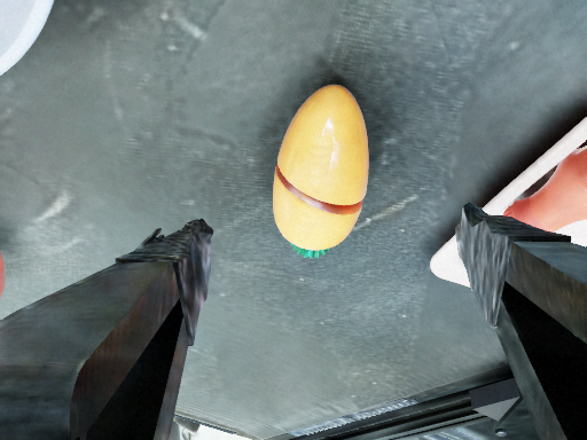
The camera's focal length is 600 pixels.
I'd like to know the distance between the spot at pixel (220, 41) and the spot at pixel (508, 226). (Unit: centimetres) 11.2 cm
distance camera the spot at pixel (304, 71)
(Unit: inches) 8.1 in
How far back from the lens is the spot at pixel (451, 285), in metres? 0.322 m
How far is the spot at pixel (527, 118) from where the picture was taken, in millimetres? 223 mm
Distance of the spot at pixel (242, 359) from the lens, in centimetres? 40.0 cm
